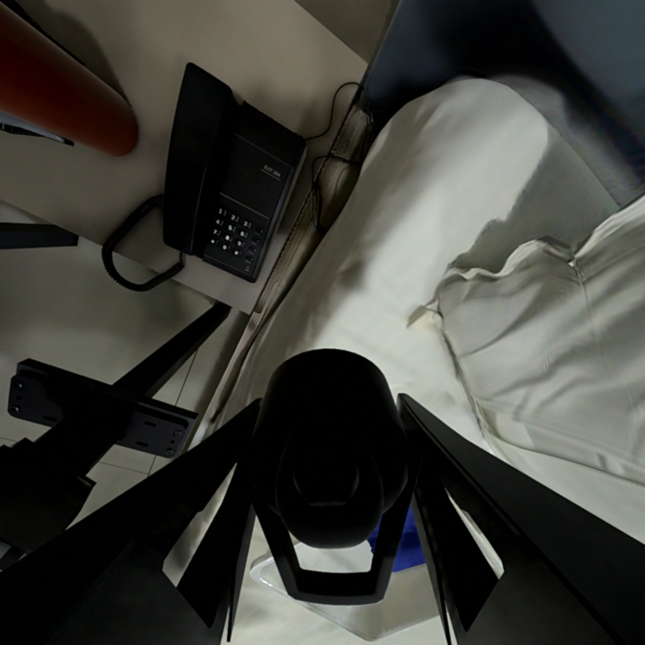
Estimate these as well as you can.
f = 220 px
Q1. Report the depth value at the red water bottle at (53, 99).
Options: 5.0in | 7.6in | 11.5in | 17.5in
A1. 7.6in

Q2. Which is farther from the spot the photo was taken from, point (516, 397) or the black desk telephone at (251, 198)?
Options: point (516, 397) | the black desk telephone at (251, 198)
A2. the black desk telephone at (251, 198)

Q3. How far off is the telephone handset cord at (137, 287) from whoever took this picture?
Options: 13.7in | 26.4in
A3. 13.7in

